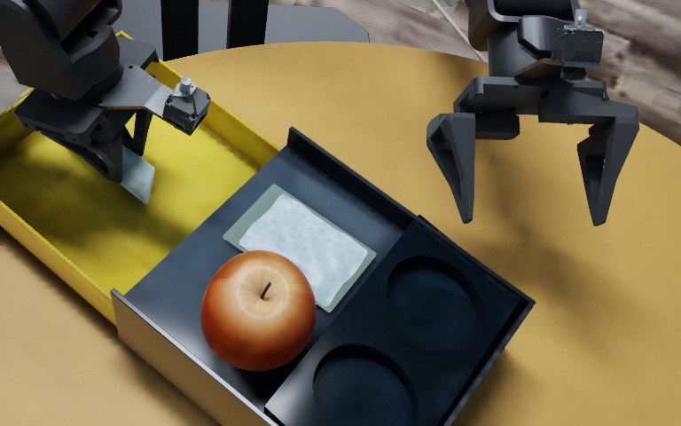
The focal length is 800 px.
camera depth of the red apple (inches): 20.7
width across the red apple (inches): 3.0
